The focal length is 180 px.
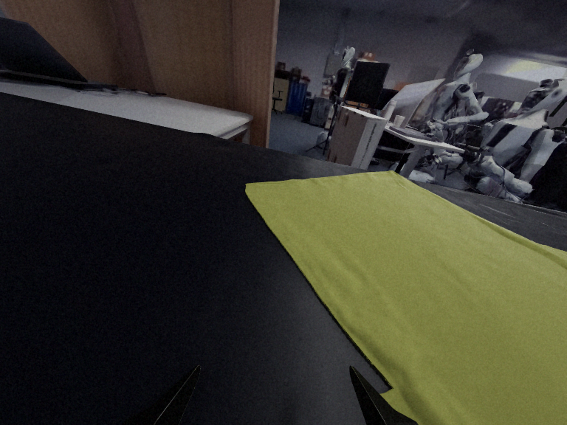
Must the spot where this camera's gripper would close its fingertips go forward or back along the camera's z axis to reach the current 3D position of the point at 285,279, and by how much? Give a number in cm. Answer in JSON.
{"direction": "forward", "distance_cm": 8.4}

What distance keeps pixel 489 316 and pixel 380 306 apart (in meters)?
0.126

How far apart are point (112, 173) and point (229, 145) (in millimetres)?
285

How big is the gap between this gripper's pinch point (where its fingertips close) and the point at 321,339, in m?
0.060

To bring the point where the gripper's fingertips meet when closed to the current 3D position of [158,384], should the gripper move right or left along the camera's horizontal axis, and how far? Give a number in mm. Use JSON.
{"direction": "left", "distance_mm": 75}

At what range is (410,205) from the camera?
1.246 ft

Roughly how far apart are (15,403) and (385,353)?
0.236m

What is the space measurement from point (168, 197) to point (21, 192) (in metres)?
0.168

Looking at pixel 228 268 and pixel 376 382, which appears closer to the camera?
pixel 376 382

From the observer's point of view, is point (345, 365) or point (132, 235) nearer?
point (345, 365)

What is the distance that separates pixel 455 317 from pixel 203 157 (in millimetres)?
493

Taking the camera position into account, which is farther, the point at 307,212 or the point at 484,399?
the point at 307,212

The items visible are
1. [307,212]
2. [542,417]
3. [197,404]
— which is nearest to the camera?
[197,404]

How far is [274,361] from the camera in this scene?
13.2 centimetres

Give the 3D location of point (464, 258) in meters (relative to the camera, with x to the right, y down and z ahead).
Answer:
(0.270, 0.069, 0.264)

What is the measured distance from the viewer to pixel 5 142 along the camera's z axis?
0.323 m

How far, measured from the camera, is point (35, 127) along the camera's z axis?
39.6 cm

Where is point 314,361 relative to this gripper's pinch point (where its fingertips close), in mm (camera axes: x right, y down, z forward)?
(29, 27, 30)

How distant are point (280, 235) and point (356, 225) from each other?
0.134m

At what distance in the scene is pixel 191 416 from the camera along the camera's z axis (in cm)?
10.5

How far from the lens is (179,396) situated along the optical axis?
79 millimetres

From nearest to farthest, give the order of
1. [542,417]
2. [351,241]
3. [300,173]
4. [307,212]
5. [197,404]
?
[197,404] → [542,417] → [351,241] → [307,212] → [300,173]

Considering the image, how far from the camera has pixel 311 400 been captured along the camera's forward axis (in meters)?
0.118

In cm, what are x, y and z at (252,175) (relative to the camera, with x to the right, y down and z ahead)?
(-6.8, -8.0, 37.9)

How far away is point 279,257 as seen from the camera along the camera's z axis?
8.35 inches

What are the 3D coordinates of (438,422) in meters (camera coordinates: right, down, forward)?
(0.101, 0.137, 0.115)

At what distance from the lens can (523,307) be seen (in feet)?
0.682
